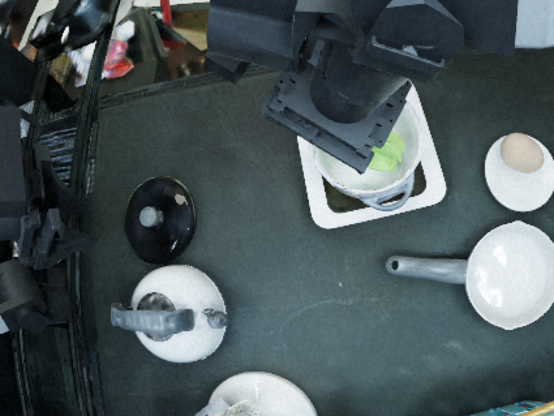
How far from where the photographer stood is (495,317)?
0.34 metres

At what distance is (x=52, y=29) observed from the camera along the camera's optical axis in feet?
1.88

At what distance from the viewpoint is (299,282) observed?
0.42 meters

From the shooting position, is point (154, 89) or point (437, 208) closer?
point (437, 208)

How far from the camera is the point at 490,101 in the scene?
1.300 ft

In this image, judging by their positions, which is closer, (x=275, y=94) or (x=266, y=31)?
(x=266, y=31)

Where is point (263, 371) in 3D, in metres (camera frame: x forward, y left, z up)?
(0.413, 0.021, -0.199)

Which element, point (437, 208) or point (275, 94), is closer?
point (275, 94)

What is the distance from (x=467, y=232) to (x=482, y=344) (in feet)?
0.45

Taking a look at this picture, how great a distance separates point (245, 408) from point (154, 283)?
0.573 ft

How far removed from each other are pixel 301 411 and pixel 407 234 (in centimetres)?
24.5

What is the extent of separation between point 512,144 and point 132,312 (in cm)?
44.4

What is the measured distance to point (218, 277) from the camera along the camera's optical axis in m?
0.45

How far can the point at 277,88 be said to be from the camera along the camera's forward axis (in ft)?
0.93

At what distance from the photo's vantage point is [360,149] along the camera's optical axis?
274mm

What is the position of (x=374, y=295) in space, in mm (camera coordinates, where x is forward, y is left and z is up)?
(397, -109, -102)

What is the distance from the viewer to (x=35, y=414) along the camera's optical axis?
0.49 m
